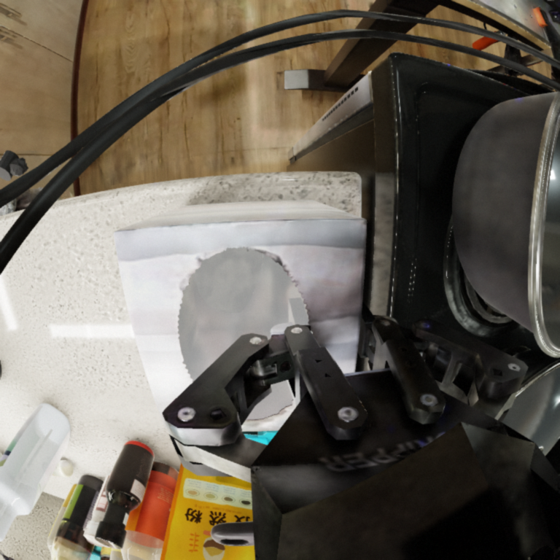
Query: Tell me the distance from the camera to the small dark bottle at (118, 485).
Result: 0.245 metres
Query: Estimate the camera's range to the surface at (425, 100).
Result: 0.168 metres
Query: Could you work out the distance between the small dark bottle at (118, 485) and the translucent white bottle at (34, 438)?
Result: 0.130 metres
